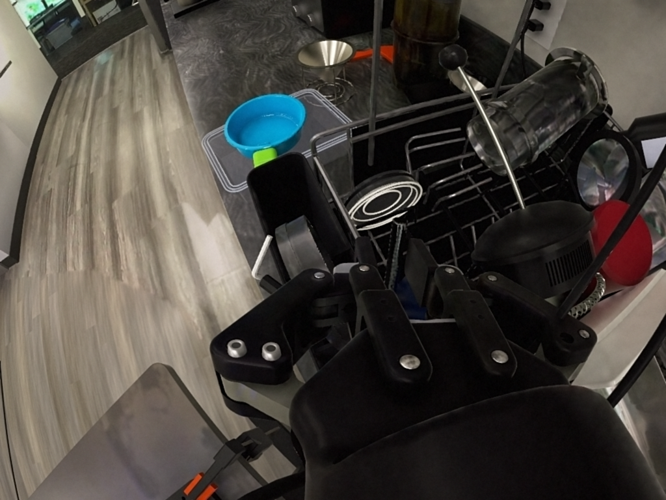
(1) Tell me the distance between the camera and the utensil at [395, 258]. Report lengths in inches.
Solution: 6.6 inches
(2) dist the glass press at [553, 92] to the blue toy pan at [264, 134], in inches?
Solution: 15.1 inches
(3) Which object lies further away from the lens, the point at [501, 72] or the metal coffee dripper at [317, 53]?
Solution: the metal coffee dripper at [317, 53]
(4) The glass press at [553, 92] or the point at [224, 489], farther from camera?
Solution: the point at [224, 489]
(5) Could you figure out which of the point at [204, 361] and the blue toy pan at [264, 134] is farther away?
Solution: the point at [204, 361]
